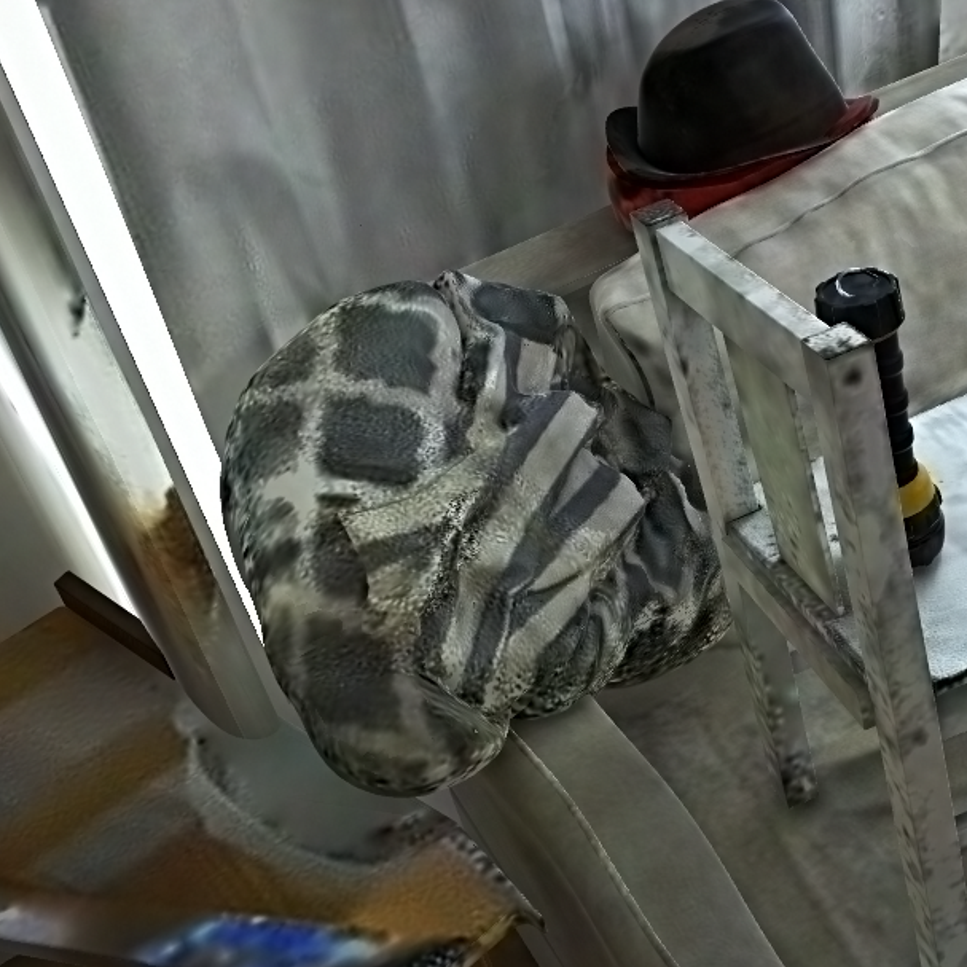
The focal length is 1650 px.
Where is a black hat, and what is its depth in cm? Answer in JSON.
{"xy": [728, 75], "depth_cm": 137.4}
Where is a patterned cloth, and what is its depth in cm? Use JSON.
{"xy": [528, 528], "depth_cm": 121.6}
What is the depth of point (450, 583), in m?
1.144
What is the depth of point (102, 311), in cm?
161.5
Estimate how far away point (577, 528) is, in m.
1.248
